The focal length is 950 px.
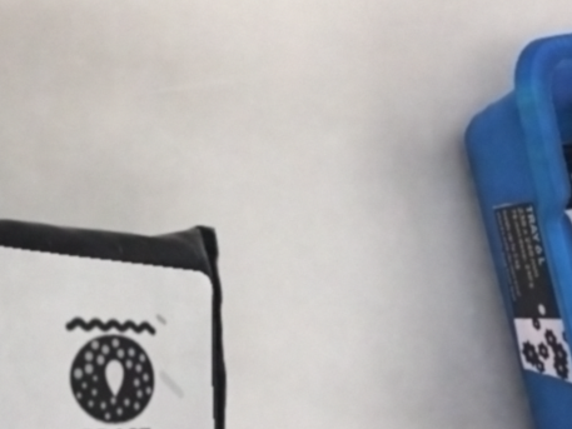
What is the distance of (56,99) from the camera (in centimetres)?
39.7

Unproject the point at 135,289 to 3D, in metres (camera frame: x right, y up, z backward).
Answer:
(-0.034, -0.017, -0.210)

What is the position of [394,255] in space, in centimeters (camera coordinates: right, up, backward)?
(5.4, -2.1, -47.7)

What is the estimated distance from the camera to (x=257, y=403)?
1.392 ft

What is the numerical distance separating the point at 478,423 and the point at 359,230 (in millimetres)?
117

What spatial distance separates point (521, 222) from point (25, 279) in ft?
1.067

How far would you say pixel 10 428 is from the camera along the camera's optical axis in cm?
17.7

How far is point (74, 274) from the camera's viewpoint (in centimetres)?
19.8

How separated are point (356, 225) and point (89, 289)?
278 millimetres

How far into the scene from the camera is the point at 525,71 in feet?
1.426

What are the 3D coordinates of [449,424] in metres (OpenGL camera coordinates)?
(0.081, -0.105, -0.478)

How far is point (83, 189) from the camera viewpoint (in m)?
0.397

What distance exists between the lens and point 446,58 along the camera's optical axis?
1.690 ft

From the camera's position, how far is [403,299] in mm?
475

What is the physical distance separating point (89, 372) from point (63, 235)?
0.030 meters

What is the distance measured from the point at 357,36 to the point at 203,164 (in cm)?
11.5

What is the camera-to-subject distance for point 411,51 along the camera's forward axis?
19.80 inches
